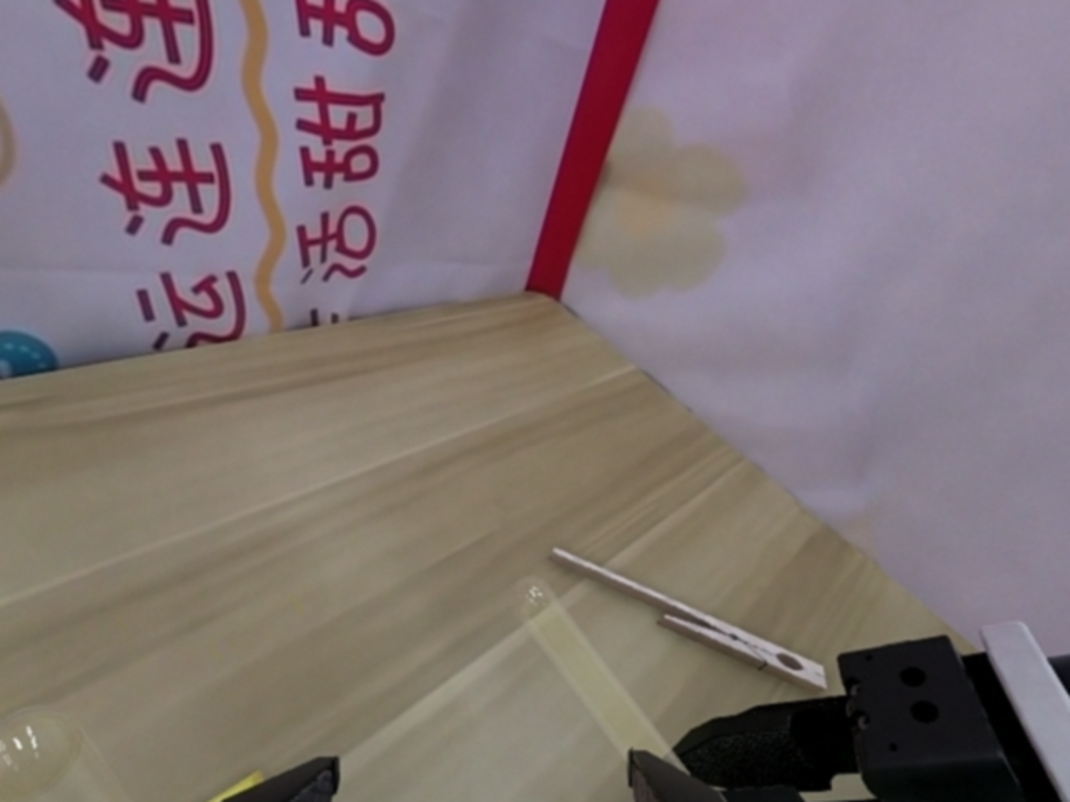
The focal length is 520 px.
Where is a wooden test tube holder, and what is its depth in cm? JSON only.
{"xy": [732, 644], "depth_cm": 31.8}
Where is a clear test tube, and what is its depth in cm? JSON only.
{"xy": [565, 659], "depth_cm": 16.1}
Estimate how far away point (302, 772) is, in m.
0.074
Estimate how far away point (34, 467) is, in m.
0.282
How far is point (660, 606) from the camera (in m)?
0.331
